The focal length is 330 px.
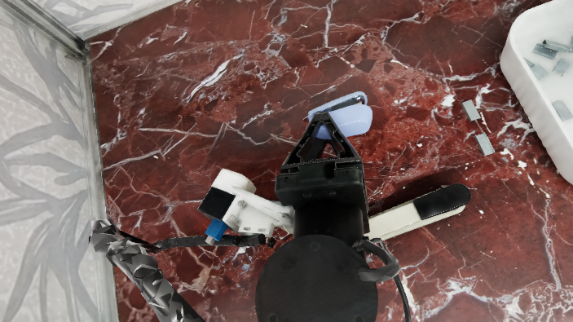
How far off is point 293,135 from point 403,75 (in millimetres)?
188

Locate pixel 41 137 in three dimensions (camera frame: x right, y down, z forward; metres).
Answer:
(-0.394, -0.038, 0.536)

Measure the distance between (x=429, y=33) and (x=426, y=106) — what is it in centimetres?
12.2

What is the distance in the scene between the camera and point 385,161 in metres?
0.46

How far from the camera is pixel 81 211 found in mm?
561

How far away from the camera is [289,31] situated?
54.6 centimetres

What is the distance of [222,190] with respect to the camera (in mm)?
305

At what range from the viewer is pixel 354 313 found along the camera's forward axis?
0.475ft

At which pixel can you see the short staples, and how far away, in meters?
(471, 108), 0.446 meters

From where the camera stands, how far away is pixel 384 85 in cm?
48.7

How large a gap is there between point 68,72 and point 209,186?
0.41 meters

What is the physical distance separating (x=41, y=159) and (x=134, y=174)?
143 mm

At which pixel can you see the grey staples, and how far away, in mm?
(484, 143), 435 mm

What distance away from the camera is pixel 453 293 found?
0.40m

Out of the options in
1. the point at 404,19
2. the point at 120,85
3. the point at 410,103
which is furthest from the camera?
the point at 120,85

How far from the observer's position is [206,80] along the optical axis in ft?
1.81

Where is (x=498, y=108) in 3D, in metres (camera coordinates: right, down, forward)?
(0.291, -0.073, 0.446)

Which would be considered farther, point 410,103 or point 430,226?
point 410,103

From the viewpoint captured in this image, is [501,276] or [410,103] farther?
[410,103]
